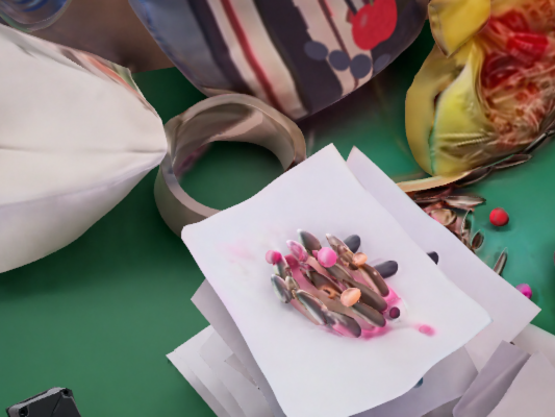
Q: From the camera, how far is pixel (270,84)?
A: That's 127 cm.
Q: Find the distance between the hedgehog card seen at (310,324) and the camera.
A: It's about 111 cm away.
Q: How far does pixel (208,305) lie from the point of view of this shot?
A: Approximately 114 cm.
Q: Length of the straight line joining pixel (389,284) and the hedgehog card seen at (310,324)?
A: The distance is about 5 cm.
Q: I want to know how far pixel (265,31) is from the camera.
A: Depth: 127 cm.
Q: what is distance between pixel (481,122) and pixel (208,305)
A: Just about 23 cm.
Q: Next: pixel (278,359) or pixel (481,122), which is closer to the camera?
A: It's pixel (278,359).
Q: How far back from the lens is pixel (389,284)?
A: Roughly 113 cm from the viewpoint.
